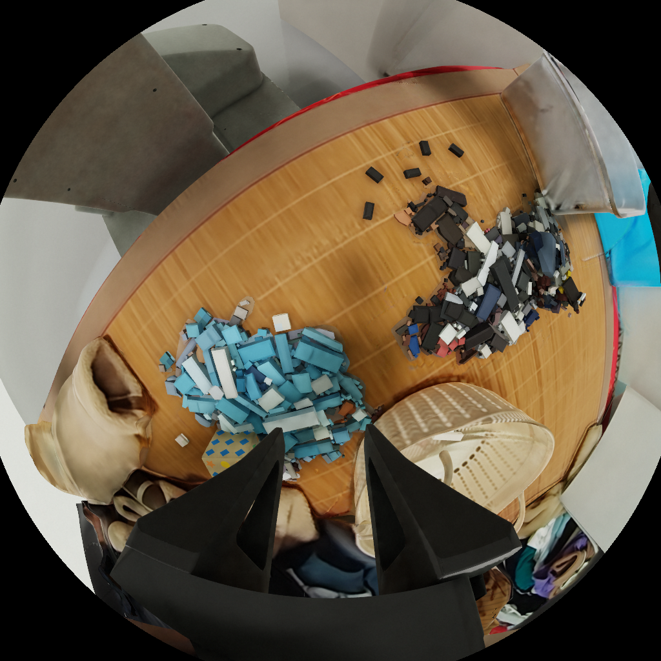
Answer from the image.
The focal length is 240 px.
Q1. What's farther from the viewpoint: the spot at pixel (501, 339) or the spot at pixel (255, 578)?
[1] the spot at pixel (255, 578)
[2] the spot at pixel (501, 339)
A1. 2

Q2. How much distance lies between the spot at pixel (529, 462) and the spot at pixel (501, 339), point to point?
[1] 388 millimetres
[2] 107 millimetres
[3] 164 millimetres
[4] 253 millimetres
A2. 3

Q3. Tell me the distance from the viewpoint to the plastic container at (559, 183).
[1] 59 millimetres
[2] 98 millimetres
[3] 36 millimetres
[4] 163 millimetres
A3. 4

